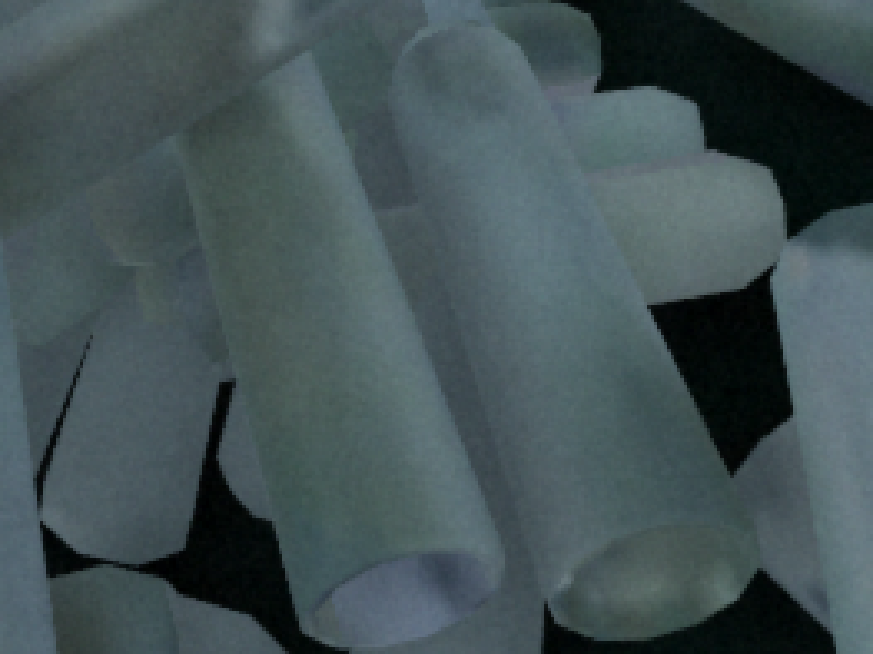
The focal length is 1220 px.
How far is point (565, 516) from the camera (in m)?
0.100
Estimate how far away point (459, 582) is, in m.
0.108
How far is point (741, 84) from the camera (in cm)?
19.7
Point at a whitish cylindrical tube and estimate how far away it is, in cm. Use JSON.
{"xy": [356, 370], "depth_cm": 10.6}
